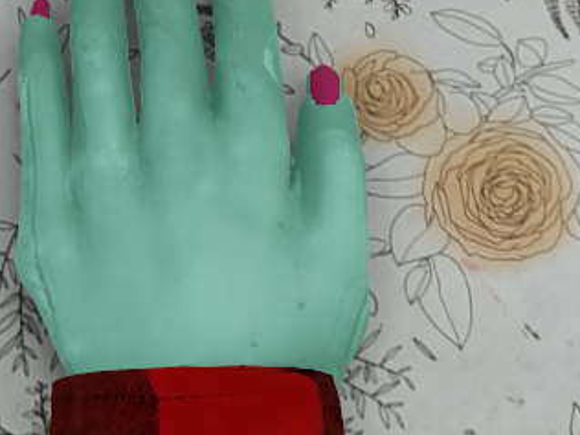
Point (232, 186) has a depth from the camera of 334 mm.
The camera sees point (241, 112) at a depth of 339 mm.
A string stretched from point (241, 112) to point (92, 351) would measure 71 mm.
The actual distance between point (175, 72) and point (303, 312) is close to 71 mm.
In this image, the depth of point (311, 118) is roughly 360 mm.
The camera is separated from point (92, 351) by 326 mm.
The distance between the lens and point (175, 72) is 343 mm.
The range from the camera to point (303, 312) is 327 mm.
